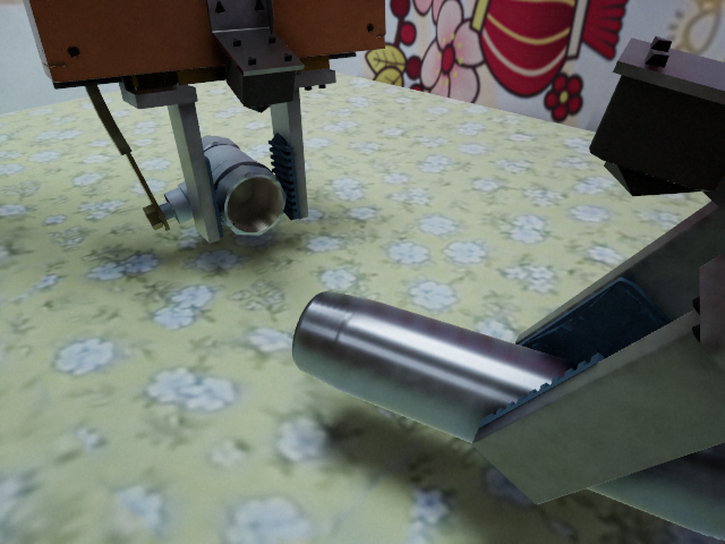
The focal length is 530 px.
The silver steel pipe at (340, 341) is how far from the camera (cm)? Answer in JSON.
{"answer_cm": 16.5}

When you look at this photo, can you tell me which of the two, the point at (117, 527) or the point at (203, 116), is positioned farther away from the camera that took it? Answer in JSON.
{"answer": "point at (203, 116)"}

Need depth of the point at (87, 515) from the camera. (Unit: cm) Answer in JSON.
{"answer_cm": 17.4}

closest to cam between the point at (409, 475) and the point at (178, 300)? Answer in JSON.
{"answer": "point at (409, 475)"}

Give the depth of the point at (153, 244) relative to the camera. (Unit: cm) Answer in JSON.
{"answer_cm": 31.9}

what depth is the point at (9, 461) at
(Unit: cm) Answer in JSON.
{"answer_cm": 19.1}

